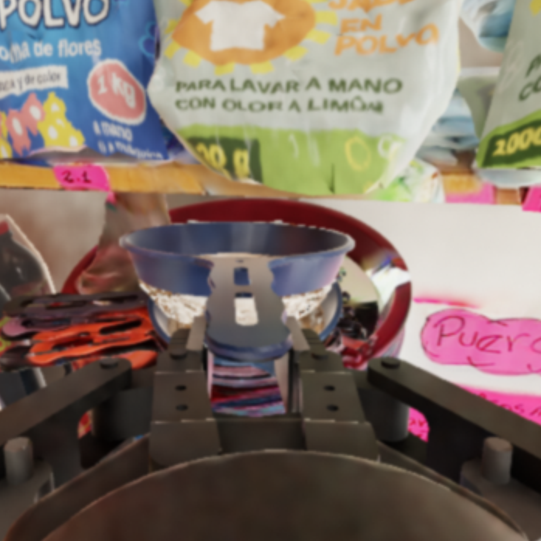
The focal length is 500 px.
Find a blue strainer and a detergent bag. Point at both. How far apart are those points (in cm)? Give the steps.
Blue strainer: at (237, 259), depth ≈ 24.9 cm
Detergent bag: at (338, 24), depth ≈ 25.6 cm
Gap across the image ≈ 13.2 cm
Depth gap = 25.6 − 24.9 = 0.7 cm
Straight-line distance = √(gap across the image² + depth gap²) = √(13.2² + 0.7²) = 13.2 cm
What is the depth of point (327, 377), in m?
0.12
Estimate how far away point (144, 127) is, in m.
0.34
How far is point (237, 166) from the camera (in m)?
0.29
